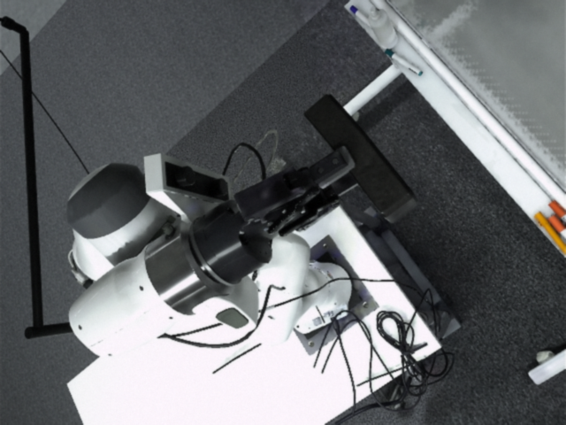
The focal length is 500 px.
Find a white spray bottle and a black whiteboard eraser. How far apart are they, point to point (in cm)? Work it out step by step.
White spray bottle: pixel (380, 29), depth ≈ 132.9 cm
Black whiteboard eraser: pixel (340, 129), depth ≈ 43.9 cm
Gap in the image plane ≈ 46.2 cm
Depth gap = 132.9 − 43.9 = 89.0 cm
Straight-line distance = √(gap in the image plane² + depth gap²) = √(46.2² + 89.0²) = 100.3 cm
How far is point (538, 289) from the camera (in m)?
1.91
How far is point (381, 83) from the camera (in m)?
2.14
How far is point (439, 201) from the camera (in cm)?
209.6
